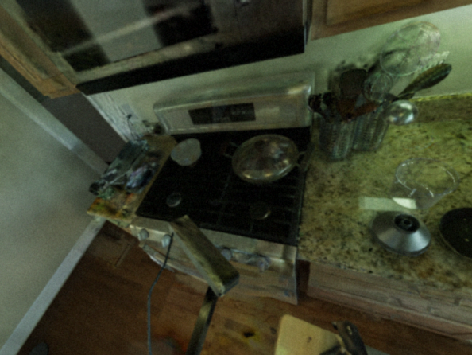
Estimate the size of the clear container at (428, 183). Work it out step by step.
Physical span ~ 15.7 cm
Edge pixels: (416, 209), (433, 159)
Span in pixels = sqrt((433 - 416)**2 + (209 - 159)**2) = 53 px
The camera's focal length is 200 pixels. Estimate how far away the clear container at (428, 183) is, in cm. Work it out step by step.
Depth = focal length * physical span / span in pixels = 200 * 15.7 / 53 = 59.2 cm
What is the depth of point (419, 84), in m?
0.588
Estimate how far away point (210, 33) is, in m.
0.423
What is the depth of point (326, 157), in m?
0.812
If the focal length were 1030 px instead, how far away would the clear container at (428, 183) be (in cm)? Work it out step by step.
Depth = focal length * physical span / span in pixels = 1030 * 15.7 / 53 = 305.1 cm
